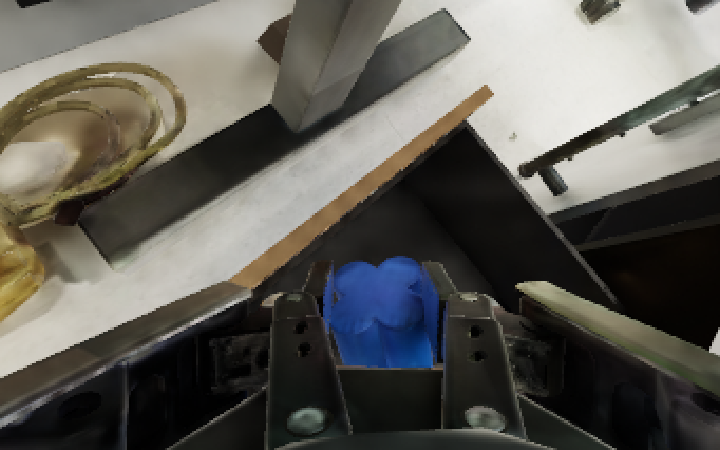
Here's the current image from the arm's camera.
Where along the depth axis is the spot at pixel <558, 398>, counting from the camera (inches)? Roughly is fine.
about 4 inches
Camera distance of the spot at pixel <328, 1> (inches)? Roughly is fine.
about 11 inches
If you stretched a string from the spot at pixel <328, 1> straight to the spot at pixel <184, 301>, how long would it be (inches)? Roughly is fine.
about 10 inches
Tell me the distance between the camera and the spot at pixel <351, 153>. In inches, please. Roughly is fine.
about 23 inches
